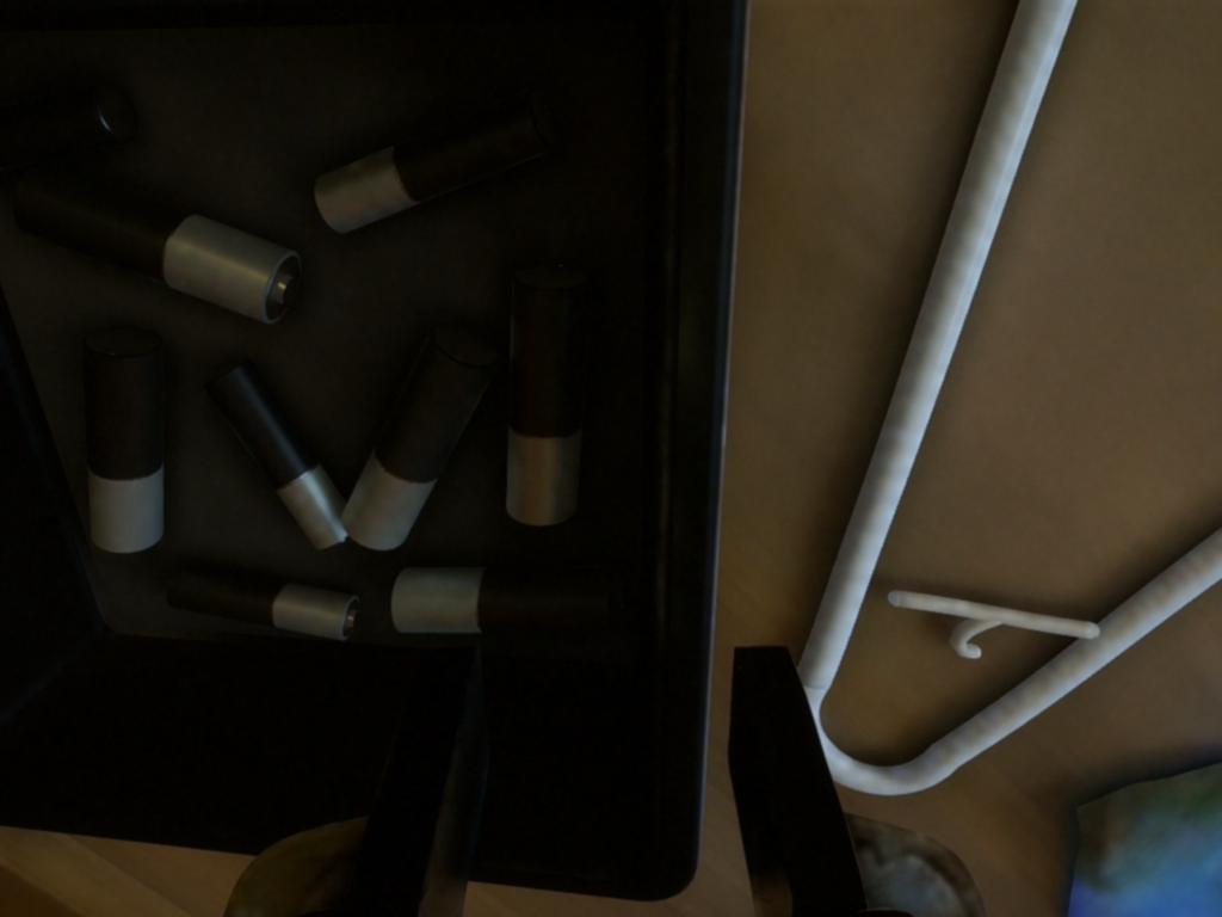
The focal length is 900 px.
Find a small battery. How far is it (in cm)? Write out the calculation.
Pixel: (288, 453)
Edges: (224, 368), (340, 543)
Size in pixels = √((340 − 224)² + (543 − 368)²) = 210 px
Actual size ≈ 4.3 cm
Depth = focal length × actual size ÷ size in pixels = 900 × 4.3 ÷ 210 = 18.4 cm
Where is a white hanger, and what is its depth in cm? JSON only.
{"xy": [862, 548], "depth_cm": 18.1}
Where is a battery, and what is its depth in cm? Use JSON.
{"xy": [127, 434], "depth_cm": 18.4}
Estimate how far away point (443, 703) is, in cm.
10.2
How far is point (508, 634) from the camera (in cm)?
21.1
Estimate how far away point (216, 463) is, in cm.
20.0
